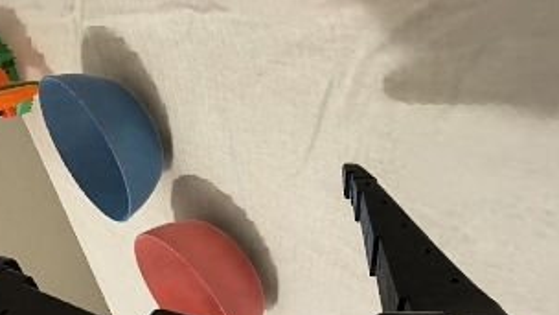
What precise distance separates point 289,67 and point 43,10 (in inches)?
11.57

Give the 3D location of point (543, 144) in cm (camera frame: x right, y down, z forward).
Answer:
(9.0, -0.5, 12.3)

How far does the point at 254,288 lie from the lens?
284 mm

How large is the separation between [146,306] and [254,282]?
36.7 centimetres

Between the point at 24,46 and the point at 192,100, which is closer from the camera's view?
the point at 192,100

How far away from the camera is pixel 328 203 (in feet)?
0.69

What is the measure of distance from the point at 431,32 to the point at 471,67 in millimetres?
19

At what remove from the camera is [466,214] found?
0.16 m

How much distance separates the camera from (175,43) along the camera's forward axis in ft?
0.76

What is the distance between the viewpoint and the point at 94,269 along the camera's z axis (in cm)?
71.2

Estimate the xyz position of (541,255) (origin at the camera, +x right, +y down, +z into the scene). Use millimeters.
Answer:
(101, 36, 144)

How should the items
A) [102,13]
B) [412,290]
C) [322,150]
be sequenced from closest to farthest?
[412,290] < [322,150] < [102,13]

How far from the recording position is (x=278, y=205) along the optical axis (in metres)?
0.24

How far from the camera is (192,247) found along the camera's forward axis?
26.9 cm

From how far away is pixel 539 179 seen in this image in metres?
0.13

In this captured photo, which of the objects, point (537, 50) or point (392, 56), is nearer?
point (537, 50)

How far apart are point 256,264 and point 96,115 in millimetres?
159
